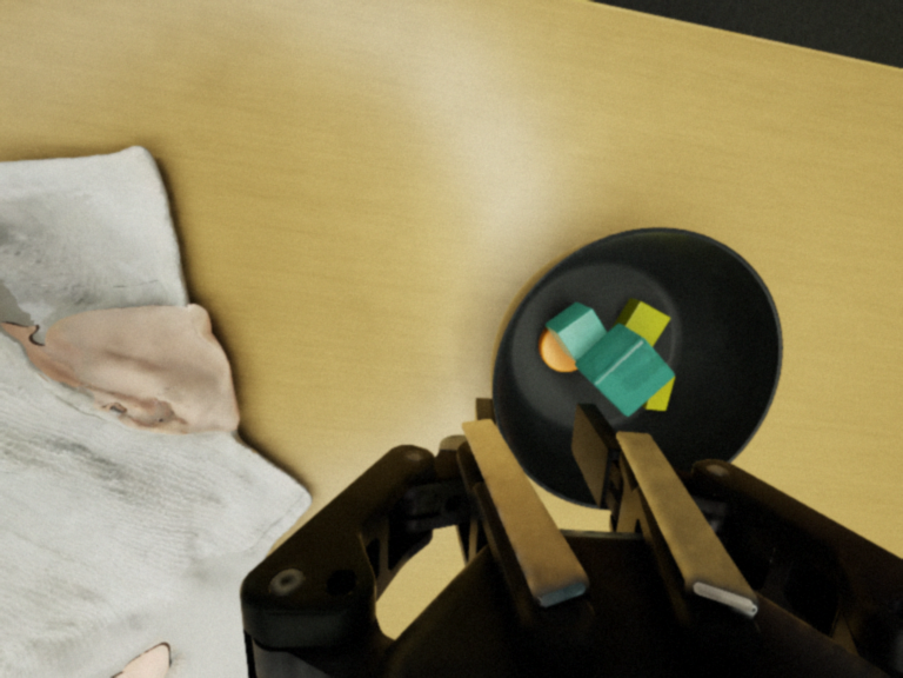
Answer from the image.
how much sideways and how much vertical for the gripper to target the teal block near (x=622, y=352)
I'd say 0.062 metres right and 0.008 metres up.
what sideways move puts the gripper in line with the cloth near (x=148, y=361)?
About 0.219 metres left.
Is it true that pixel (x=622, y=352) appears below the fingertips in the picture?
No.
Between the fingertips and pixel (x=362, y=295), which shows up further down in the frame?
The fingertips are further down in the frame.
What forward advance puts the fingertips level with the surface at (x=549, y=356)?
0.123 metres in the pointing direction.
